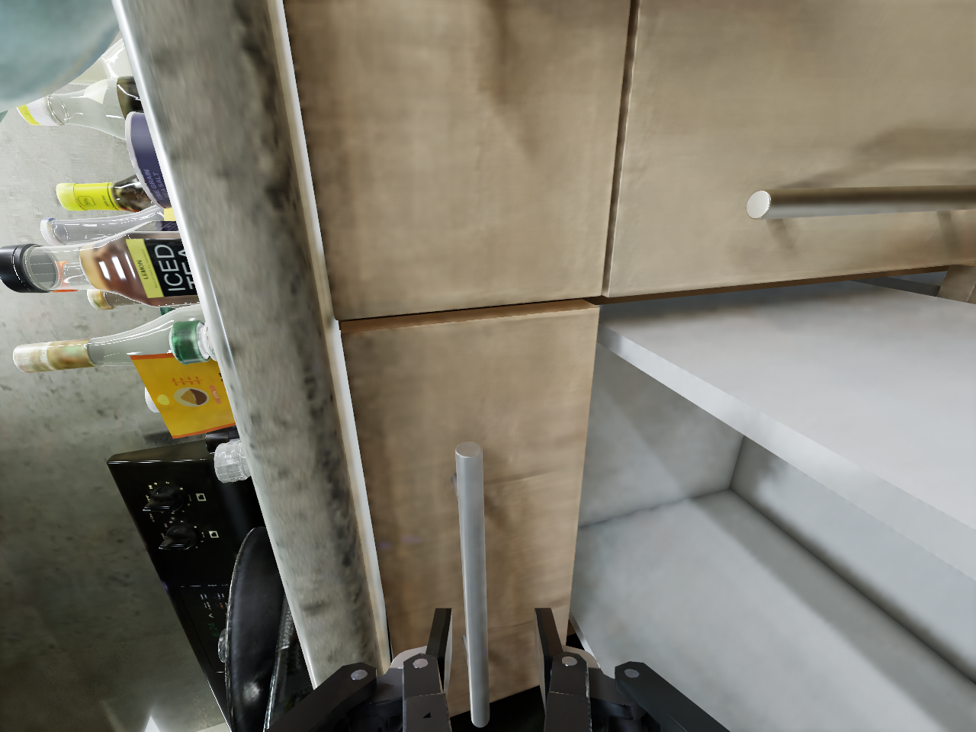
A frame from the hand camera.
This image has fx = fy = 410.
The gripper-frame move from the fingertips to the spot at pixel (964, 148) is 0.270 m right, 0.244 m up and 0.033 m forward.
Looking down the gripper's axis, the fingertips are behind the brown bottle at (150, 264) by 0.133 m.
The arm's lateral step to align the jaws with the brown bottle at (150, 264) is 0.274 m left.
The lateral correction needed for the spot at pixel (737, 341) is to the right.
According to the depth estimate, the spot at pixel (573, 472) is 0.244 m from the camera.
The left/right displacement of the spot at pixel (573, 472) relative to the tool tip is 0.048 m right.
